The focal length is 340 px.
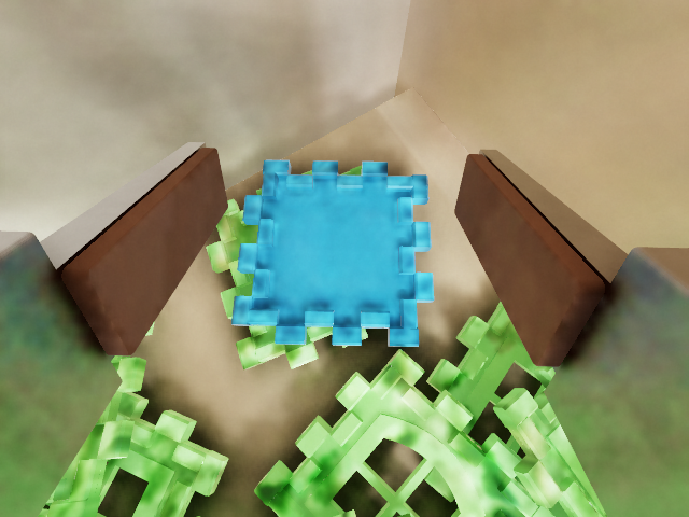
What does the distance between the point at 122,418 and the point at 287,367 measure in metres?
0.04

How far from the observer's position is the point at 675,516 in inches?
1.17

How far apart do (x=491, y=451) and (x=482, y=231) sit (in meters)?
0.05

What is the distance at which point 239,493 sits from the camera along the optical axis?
0.280ft

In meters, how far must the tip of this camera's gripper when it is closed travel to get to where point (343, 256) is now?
0.02

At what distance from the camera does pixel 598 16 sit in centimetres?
6.0

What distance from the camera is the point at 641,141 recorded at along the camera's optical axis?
6.5cm

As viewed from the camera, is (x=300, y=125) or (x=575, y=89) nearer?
(x=575, y=89)

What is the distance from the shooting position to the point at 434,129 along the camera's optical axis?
0.372ft

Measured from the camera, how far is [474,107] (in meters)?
0.10

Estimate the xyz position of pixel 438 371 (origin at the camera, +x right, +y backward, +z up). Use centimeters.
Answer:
(2.5, -8.8, -2.9)

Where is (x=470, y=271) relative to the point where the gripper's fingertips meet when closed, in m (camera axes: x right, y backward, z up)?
(0.038, -0.020, -0.022)

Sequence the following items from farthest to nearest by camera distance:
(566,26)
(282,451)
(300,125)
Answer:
(300,125) > (282,451) > (566,26)

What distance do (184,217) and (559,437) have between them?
3.55 inches

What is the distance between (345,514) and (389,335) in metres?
0.04

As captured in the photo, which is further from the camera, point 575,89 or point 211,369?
point 211,369

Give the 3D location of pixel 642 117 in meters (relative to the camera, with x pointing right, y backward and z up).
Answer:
(0.055, -0.062, 0.026)

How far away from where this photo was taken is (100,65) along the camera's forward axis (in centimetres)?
6.8

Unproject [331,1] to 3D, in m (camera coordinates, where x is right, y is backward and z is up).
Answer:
(-0.003, -0.084, 0.064)

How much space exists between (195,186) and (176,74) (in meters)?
0.03

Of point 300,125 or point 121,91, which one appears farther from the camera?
point 300,125

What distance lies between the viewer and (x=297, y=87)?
0.333 ft

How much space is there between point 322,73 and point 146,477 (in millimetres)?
117

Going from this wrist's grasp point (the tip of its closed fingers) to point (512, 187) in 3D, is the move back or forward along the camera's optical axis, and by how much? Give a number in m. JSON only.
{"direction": "back", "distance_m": 0.020}

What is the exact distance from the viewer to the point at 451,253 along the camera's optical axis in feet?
0.33

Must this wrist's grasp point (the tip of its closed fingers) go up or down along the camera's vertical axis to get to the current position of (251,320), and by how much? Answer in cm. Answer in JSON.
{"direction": "down", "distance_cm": 3.4}

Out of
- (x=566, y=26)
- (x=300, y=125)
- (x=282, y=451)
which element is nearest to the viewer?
(x=566, y=26)
